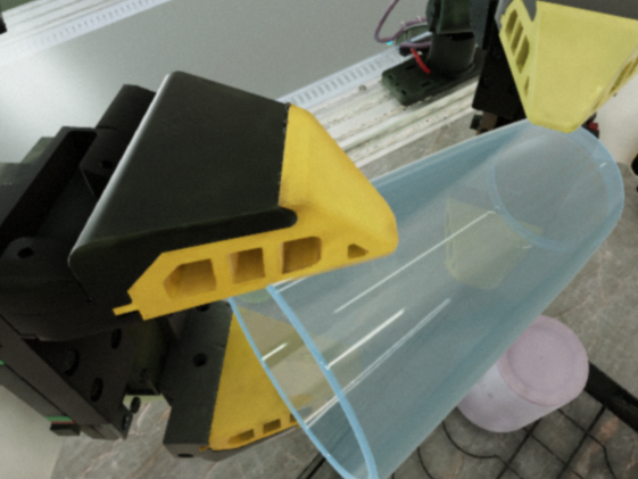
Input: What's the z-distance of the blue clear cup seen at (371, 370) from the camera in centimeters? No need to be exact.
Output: The depth is 9 cm.
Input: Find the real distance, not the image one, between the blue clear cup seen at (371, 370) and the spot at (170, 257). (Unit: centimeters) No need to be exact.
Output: ~5 cm
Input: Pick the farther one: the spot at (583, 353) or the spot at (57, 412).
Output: The spot at (583, 353) is deeper.
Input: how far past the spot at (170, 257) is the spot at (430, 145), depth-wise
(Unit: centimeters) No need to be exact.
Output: 46 cm farther.
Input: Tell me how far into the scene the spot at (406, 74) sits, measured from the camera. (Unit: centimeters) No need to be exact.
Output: Roughly 59 cm from the viewpoint.
